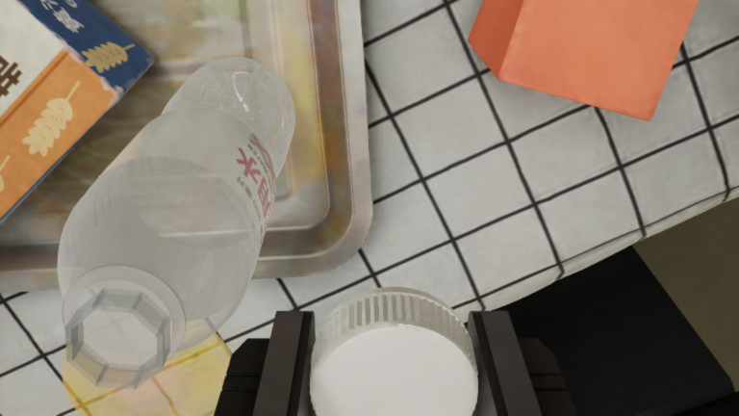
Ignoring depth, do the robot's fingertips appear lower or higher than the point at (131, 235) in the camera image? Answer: lower
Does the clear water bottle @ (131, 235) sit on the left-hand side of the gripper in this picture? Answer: yes
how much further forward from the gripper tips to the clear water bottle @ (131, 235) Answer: 6.2 cm
